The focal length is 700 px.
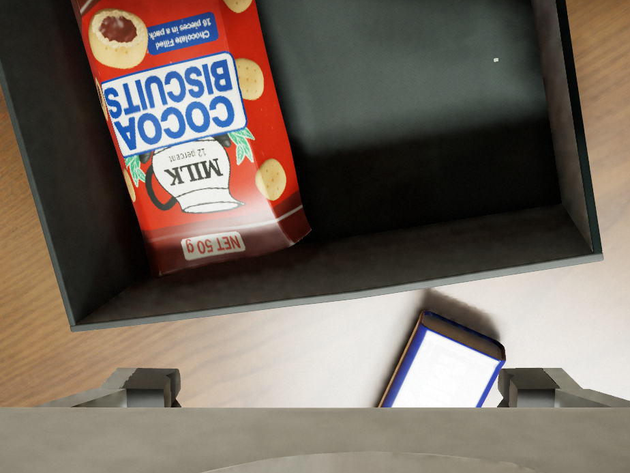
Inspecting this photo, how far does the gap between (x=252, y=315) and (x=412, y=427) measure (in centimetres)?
23.6

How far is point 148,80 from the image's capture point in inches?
10.82

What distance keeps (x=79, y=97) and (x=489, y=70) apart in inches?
6.75

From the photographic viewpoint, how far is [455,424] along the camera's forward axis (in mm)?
112

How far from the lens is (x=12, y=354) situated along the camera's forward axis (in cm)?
37.8

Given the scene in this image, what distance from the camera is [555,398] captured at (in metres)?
0.153

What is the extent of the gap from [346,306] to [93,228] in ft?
0.389

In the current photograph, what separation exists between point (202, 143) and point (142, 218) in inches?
1.69

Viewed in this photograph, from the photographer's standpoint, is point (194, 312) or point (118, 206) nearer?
point (194, 312)

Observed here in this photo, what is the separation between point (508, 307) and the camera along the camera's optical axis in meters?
0.315

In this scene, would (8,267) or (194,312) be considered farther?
(8,267)

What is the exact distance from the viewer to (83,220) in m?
0.286

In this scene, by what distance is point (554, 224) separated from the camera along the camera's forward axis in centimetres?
26.6

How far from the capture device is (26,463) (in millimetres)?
101

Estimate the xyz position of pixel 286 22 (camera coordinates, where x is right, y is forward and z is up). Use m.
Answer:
(-0.012, 0.300, 0.091)

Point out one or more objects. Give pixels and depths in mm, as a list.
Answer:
- red biscuit box (246, 200): 278 mm

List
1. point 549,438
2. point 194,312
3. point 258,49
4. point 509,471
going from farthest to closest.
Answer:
point 258,49, point 194,312, point 549,438, point 509,471

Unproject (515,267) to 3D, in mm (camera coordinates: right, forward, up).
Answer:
(66, 229, -10)
